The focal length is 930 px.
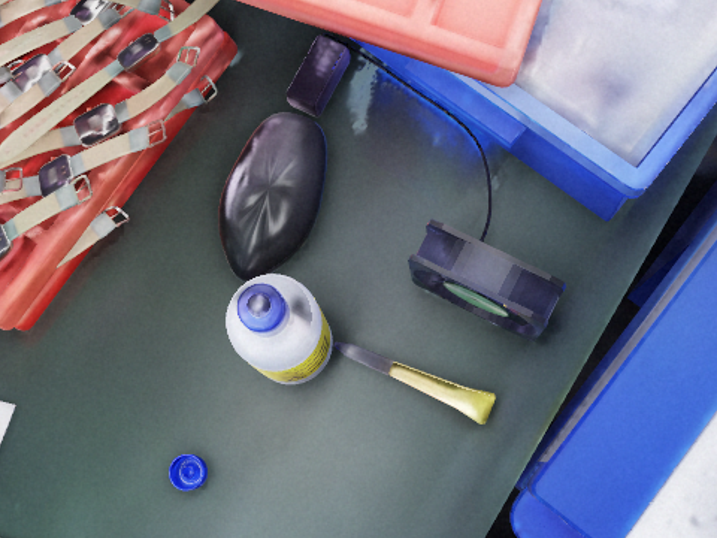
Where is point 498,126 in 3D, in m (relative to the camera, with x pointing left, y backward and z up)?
(-0.117, -0.789, 0.120)

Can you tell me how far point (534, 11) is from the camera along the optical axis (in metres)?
0.722

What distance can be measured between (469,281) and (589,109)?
0.167 m

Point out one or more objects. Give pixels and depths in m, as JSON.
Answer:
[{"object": "white bottle", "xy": [293, 362], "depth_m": 0.762}, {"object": "black fan", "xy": [457, 260], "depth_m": 0.757}, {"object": "red tray", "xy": [217, 66], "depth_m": 0.923}]

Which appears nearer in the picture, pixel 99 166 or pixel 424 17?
pixel 424 17

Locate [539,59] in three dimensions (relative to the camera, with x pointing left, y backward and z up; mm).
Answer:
(-147, -761, 170)

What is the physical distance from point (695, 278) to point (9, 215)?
62.6cm

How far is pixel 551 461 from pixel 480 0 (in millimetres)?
388

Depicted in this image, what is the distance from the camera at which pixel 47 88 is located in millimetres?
858

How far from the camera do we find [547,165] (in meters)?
0.856

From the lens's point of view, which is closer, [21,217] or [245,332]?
[245,332]

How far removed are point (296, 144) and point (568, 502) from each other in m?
0.406

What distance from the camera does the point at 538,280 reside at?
75.7 centimetres

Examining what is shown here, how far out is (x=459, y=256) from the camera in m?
0.758

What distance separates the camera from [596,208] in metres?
0.863

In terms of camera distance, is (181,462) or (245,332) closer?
(245,332)

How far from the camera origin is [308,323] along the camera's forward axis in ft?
2.456

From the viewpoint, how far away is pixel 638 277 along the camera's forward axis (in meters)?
1.609
